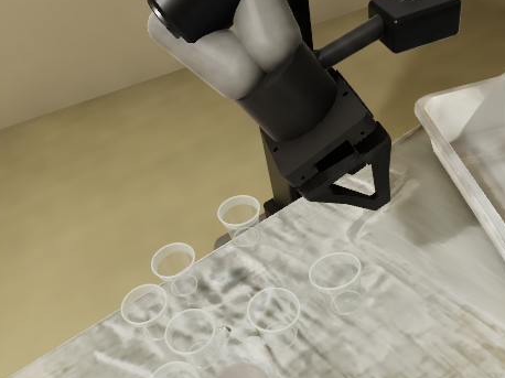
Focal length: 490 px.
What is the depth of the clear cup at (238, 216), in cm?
55.9
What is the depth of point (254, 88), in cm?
30.5
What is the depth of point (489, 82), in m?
0.552
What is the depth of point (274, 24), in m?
0.286
